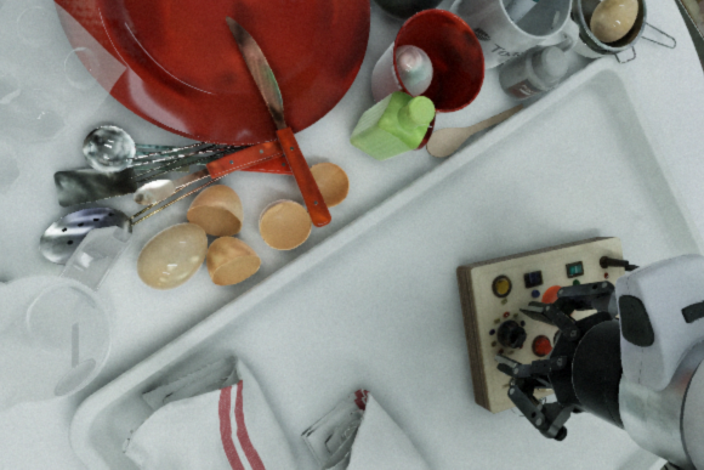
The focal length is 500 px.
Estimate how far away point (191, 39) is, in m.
0.438
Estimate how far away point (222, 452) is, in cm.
39.4
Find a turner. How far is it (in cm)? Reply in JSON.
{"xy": [86, 183], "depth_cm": 41.0}
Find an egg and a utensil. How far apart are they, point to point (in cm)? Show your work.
Egg: at (187, 243), depth ≈ 40.3 cm
Utensil: at (264, 75), depth ≈ 44.7 cm
Offset in the image plane ≈ 15.5 cm
Depth offset = 44.7 - 40.3 = 4.4 cm
Straight-line distance = √(offset in the image plane² + depth offset²) = √(15.5² + 4.4²) = 16.1 cm
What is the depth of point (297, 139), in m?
0.477
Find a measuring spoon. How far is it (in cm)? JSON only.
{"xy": [81, 371], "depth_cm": 34.5}
